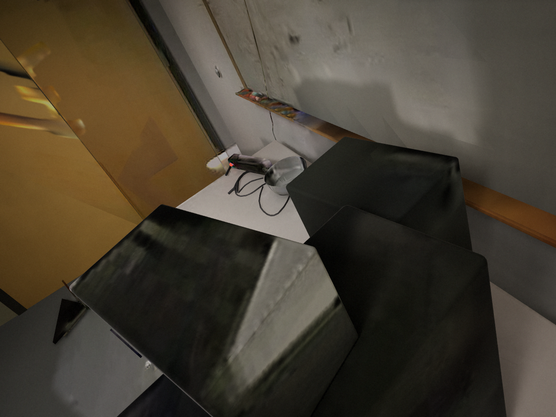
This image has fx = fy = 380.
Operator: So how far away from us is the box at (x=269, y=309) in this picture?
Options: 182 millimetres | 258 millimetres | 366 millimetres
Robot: 258 millimetres
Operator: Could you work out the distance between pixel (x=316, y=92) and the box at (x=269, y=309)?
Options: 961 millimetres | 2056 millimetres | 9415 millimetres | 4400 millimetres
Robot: 961 millimetres
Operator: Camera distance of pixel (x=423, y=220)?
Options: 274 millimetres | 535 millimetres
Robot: 535 millimetres
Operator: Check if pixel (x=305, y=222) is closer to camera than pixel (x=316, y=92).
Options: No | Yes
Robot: Yes
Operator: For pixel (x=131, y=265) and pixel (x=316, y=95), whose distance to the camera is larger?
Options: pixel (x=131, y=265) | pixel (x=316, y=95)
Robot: pixel (x=316, y=95)
